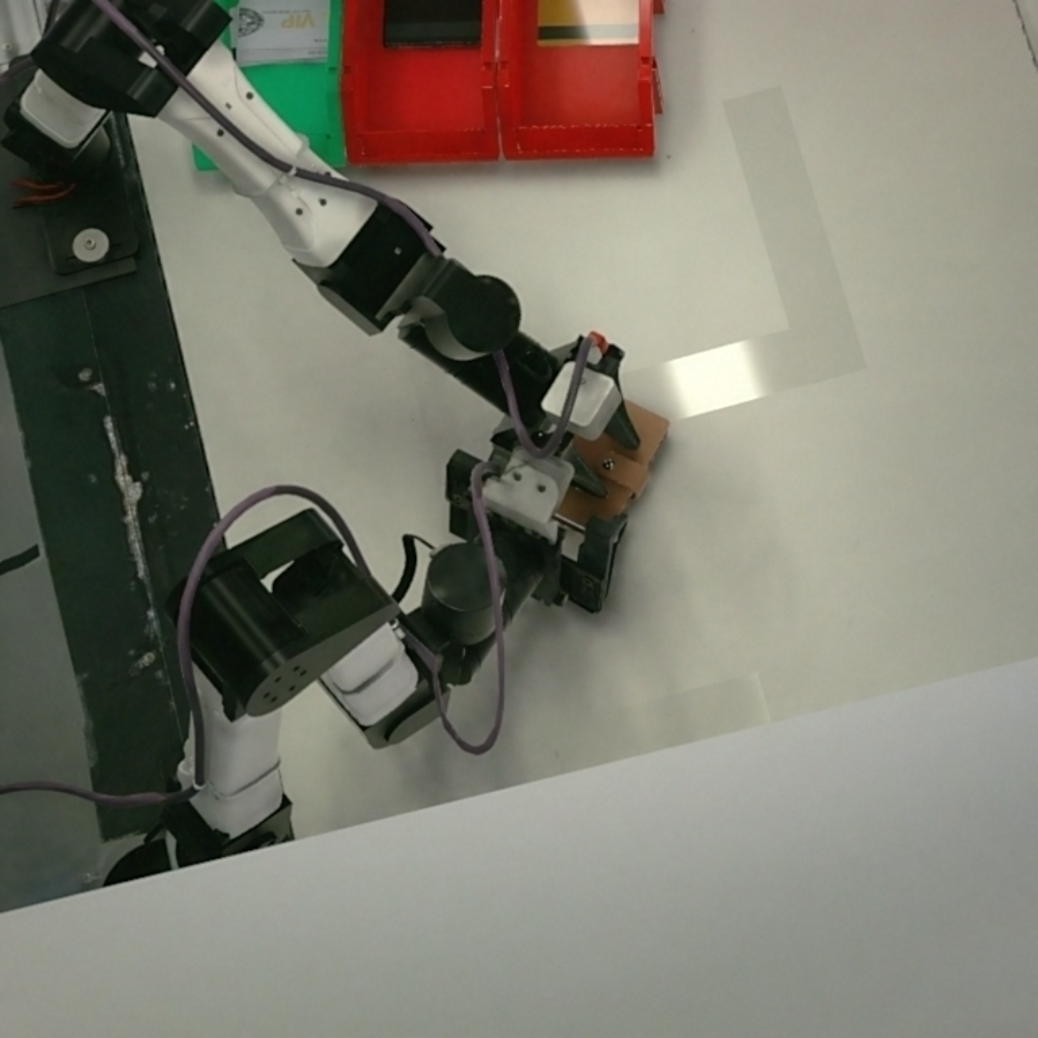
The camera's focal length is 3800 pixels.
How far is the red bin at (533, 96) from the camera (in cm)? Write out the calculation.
Actual size ≈ 12.7 cm
Opposite edges: (497, 80), (660, 80)
Apparent size = 660 - 497 = 163 px
Depth = focal length · actual size / apparent size = 3800 · 12.7 / 163 = 296.1 cm
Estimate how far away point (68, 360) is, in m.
2.970
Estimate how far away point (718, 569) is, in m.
2.850
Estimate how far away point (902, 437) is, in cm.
287.1
